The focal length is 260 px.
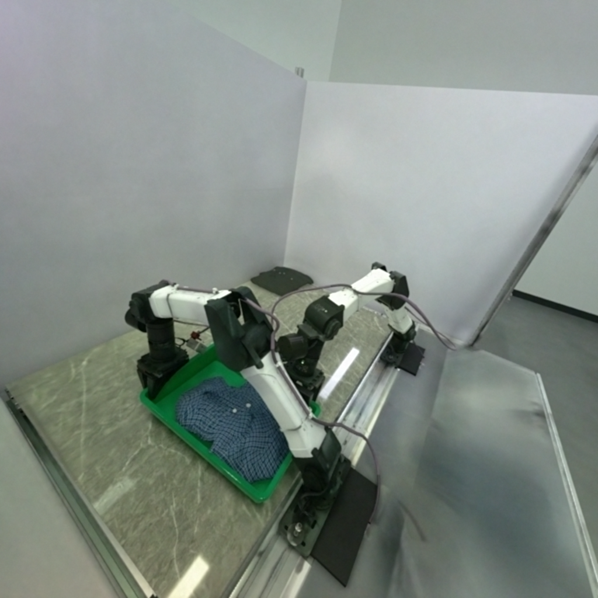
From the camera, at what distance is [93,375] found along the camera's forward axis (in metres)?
0.71

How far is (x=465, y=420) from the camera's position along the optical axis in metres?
0.77

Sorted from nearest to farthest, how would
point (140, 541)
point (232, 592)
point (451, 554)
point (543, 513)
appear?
point (232, 592) → point (140, 541) → point (451, 554) → point (543, 513)

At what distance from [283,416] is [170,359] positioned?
325mm

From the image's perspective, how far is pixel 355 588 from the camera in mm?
432

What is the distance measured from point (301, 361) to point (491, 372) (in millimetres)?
828

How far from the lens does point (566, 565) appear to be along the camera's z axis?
0.50m

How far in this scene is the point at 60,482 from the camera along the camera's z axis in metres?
0.53

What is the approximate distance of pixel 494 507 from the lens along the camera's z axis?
1.881 ft

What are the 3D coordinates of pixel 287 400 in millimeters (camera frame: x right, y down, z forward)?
(-21, 178, 452)

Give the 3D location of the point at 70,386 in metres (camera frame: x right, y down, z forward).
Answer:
(-0.596, 0.229, 0.670)

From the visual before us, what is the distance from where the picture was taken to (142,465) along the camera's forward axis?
1.778 ft

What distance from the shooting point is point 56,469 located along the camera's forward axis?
549 millimetres

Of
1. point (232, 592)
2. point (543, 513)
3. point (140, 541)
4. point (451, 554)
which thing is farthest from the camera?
point (543, 513)

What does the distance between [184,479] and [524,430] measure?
3.095ft

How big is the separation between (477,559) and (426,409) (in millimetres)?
335

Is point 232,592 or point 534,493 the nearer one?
point 232,592

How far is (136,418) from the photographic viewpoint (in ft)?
2.05

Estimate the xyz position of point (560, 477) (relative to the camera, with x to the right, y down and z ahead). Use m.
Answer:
(0.669, 0.458, 0.658)

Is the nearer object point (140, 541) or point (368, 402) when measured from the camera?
point (140, 541)

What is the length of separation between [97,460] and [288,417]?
0.43 m

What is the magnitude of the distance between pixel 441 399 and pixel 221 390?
68.6cm
